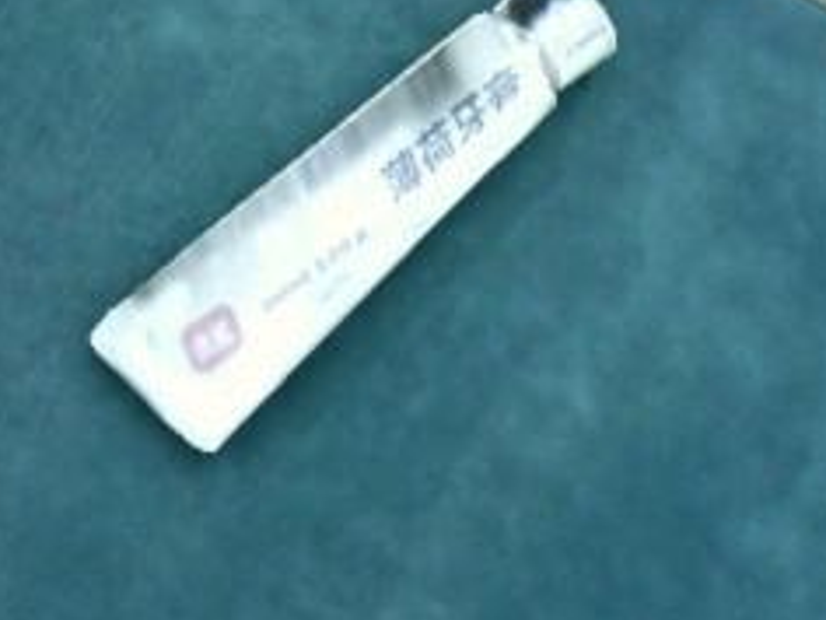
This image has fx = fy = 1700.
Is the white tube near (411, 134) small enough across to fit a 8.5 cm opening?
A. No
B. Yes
B

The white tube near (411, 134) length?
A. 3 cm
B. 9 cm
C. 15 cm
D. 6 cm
C

